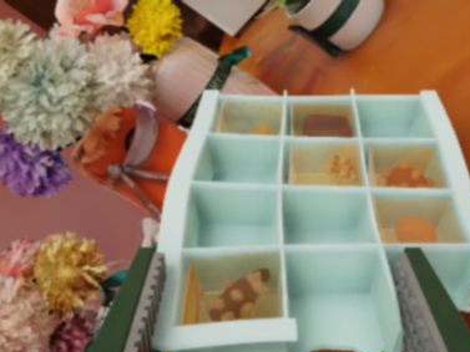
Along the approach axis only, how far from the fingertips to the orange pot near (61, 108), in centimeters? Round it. 16 cm
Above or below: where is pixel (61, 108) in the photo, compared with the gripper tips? above
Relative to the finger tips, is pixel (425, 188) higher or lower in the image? higher
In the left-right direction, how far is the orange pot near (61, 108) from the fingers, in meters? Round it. left by 0.12 m
